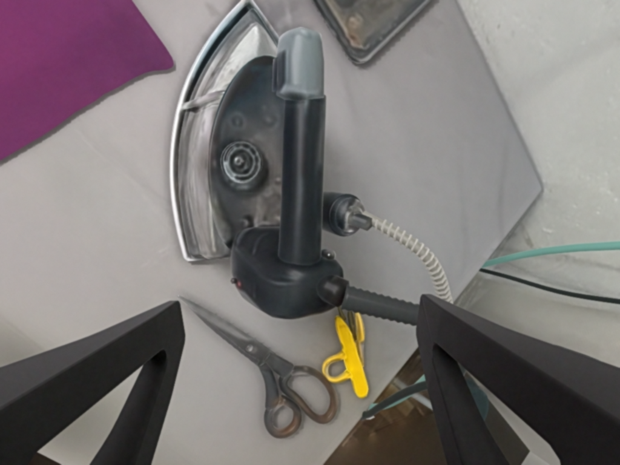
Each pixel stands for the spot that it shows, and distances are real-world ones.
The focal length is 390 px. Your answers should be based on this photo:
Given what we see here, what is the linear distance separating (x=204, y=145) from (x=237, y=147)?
0.040 meters

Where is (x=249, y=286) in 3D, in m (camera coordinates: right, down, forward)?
(-0.043, 0.038, 0.278)

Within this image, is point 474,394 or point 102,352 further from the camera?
point 474,394

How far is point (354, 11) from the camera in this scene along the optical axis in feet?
1.244

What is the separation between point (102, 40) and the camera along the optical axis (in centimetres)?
29.4

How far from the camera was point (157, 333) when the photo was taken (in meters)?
0.096

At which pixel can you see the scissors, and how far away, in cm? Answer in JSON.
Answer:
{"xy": [280, 366], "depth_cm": 39.9}

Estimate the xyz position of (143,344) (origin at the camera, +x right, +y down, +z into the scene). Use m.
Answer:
(-0.038, 0.026, 0.089)

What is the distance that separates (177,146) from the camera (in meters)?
0.329

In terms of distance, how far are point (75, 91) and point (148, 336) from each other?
0.903 feet

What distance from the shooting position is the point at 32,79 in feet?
0.915

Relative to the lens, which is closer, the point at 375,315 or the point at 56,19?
the point at 375,315

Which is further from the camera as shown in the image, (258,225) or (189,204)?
(189,204)

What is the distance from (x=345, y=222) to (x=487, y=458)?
0.676 ft

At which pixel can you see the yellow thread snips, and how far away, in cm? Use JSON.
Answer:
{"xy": [354, 363], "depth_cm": 43.9}

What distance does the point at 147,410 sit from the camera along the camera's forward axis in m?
0.094

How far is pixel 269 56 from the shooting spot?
11.54 inches

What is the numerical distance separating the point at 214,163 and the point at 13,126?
0.144 meters

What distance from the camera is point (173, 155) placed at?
0.323m

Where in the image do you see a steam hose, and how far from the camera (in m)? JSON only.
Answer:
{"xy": [442, 293], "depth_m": 0.272}

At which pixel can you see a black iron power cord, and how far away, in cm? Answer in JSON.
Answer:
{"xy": [373, 304], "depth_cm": 24.4}
